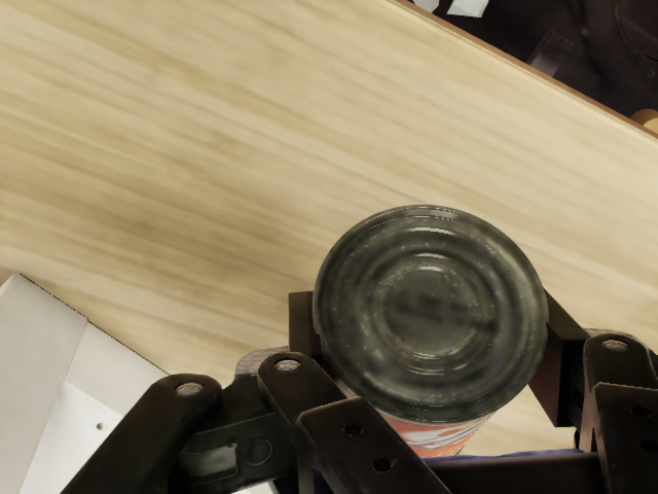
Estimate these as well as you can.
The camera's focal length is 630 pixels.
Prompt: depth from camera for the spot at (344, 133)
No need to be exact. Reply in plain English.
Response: The spot at (344, 133) is at a depth of 24 centimeters.

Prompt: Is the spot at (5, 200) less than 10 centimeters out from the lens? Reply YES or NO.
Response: NO

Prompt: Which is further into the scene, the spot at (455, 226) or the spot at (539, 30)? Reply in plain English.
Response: Measured from the camera, the farther of the spot at (455, 226) and the spot at (539, 30) is the spot at (539, 30).

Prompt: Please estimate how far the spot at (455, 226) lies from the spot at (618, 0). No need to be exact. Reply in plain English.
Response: Between the spot at (455, 226) and the spot at (618, 0), the distance is 128 centimeters.

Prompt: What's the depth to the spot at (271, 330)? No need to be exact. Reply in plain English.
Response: The distance from the camera to the spot at (271, 330) is 29 centimeters.

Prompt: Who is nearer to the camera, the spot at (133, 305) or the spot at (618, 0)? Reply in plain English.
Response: Looking at the spot at (133, 305) and the spot at (618, 0), the camera sits closer to the spot at (133, 305).

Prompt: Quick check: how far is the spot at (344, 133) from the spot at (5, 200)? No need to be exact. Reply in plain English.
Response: Between the spot at (344, 133) and the spot at (5, 200), the distance is 14 centimeters.

